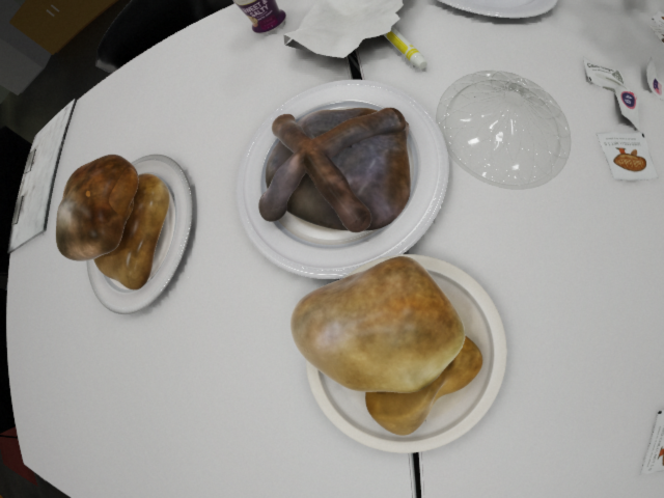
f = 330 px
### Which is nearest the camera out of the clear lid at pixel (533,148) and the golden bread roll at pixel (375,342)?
the golden bread roll

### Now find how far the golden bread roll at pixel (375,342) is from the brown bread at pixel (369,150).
~0.144 m

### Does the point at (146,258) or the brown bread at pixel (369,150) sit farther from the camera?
the point at (146,258)

